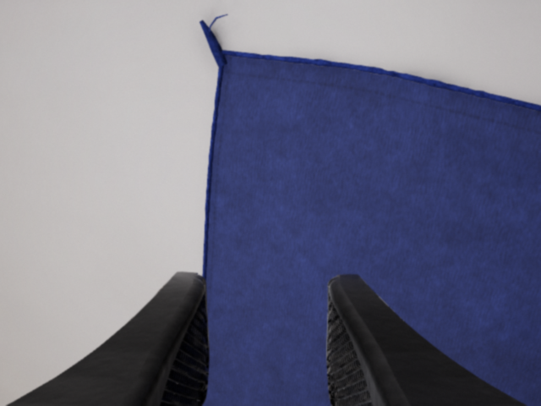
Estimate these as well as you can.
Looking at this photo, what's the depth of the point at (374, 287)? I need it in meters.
About 0.25 m
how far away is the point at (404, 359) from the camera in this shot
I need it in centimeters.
About 8 cm
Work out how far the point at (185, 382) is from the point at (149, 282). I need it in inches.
About 9 in
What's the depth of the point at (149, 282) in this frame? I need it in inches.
About 12 in
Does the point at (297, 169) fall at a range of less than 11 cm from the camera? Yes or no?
No
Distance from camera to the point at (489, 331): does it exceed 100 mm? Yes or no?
Yes
